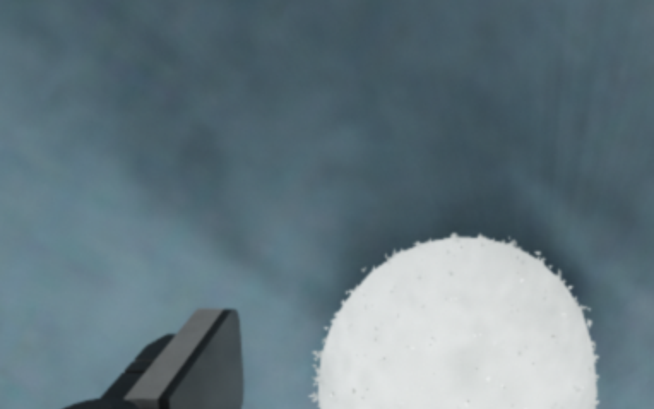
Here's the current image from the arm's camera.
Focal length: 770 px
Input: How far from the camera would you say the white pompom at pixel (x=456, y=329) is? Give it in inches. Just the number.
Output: 5.3
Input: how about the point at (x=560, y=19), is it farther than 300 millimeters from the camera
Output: No.
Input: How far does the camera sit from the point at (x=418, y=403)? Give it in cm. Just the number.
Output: 13.3
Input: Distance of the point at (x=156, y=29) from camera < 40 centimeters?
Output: Yes.
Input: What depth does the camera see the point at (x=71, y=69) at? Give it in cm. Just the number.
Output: 18.3
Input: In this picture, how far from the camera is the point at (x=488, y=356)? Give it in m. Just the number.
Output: 0.132
